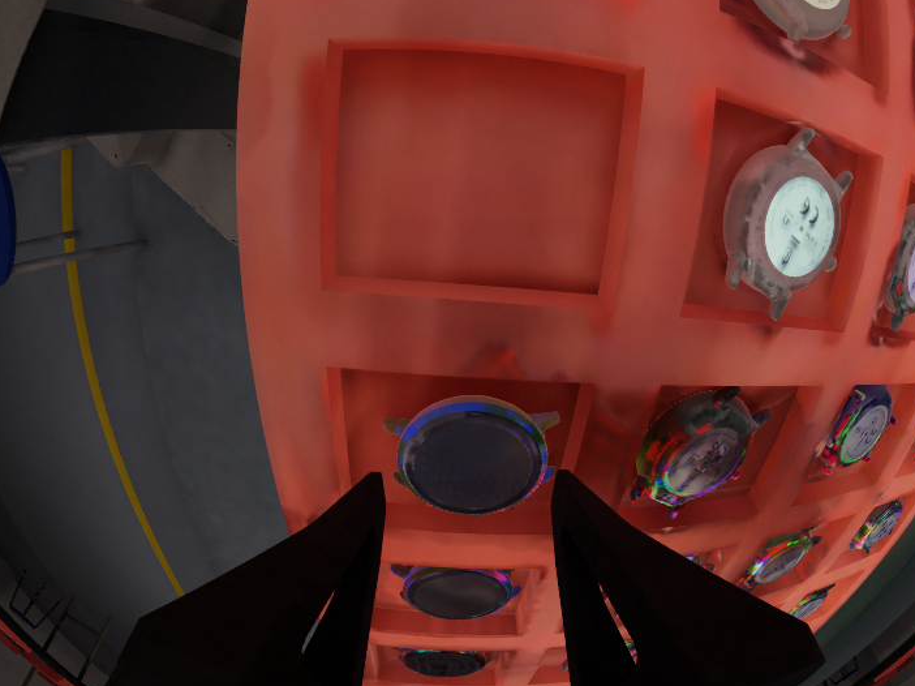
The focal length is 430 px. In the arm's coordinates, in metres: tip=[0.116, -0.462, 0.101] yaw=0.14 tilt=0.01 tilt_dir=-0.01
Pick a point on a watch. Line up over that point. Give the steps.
Watch: pixel (675, 446)
Where the gripper would land: (467, 471)
Error right in the picture ≈ 0.061 m
Error up in the picture ≈ 0.005 m
Picture right, in the arm's axes = (cos(yaw), sin(yaw)) = (cos(0.14), sin(0.14)) = (0.990, 0.140)
Picture up, in the arm's axes = (-sin(yaw), cos(yaw)) = (-0.140, 0.990)
Move = error right * picture right + error up * picture up = 0.061 * (0.990, 0.140) + 0.005 * (-0.140, 0.990) = (0.060, 0.013) m
Goal = tip + move = (0.116, -0.462) + (0.060, 0.013) = (0.176, -0.449) m
Distance to move = sqrt(0.060^2 + 0.013^2) = 0.061 m
Lined up before the move (within 0.02 m)? 0.061 >= 0.02, so no
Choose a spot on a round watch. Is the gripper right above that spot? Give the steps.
Round watch: pixel (445, 444)
Where the gripper would land: (467, 471)
Error right in the picture ≈ -0.007 m
Error up in the picture ≈ 0.010 m
Picture right, in the arm's axes = (cos(yaw), sin(yaw)) = (cos(0.14), sin(0.14)) = (0.990, 0.140)
Picture up, in the arm's axes = (-sin(yaw), cos(yaw)) = (-0.140, 0.990)
Move = error right * picture right + error up * picture up = -0.007 * (0.990, 0.140) + 0.010 * (-0.140, 0.990) = (-0.008, 0.009) m
Goal = tip + move = (0.116, -0.462) + (-0.008, 0.009) = (0.108, -0.453) m
Distance to move = sqrt((-0.008)^2 + 0.009^2) = 0.012 m
Lined up (within 0.02 m)? 0.012 < 0.02, so yes
